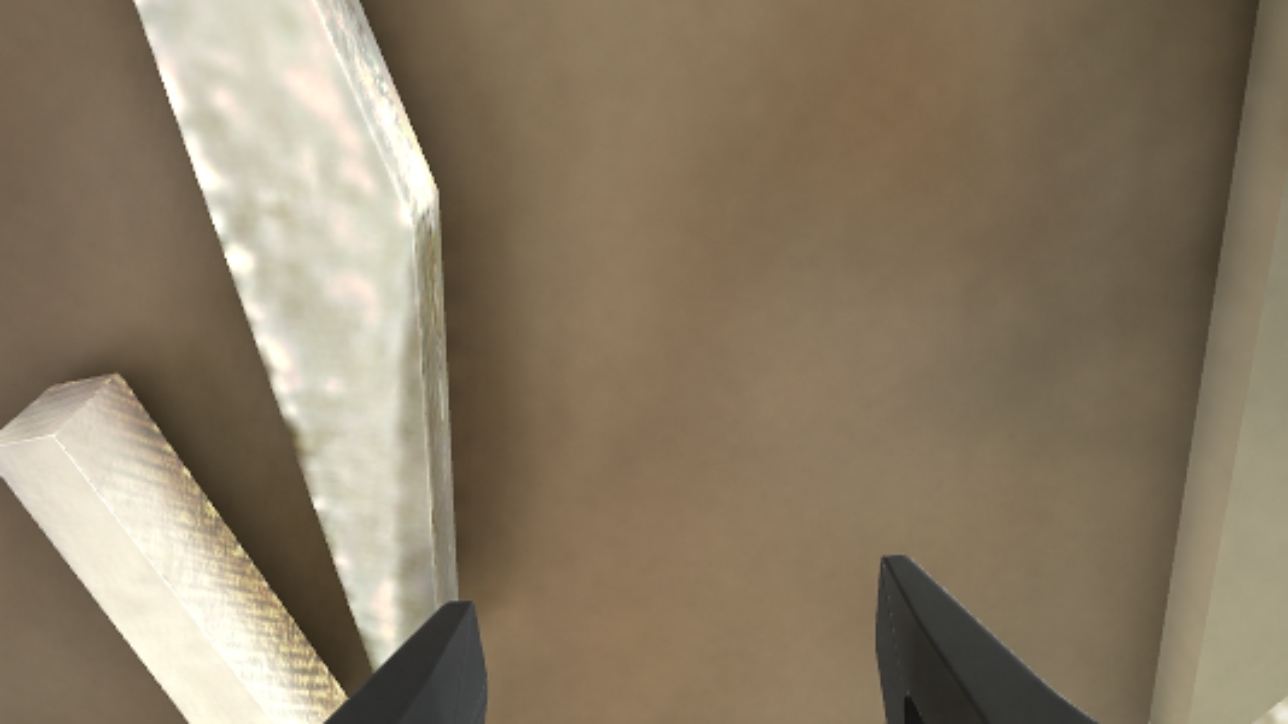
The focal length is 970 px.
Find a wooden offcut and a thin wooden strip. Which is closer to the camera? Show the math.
Wooden offcut: at (273, 80), depth ≈ 11.5 cm
Thin wooden strip: at (150, 587), depth ≈ 14.4 cm
Compare the depths: 11.5 < 14.4
Closer to the camera: wooden offcut
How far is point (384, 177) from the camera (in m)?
0.12
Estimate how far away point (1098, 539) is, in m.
0.17
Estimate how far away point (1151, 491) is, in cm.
16.7
